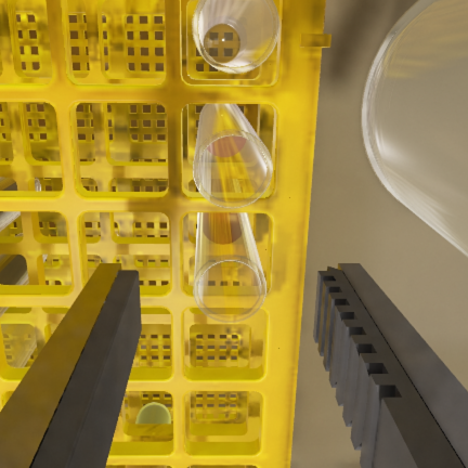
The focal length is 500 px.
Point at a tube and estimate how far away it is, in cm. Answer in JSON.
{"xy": [236, 272], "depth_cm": 10.2}
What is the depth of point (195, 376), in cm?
10.9
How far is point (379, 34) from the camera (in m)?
0.145
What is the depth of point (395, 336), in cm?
6.1
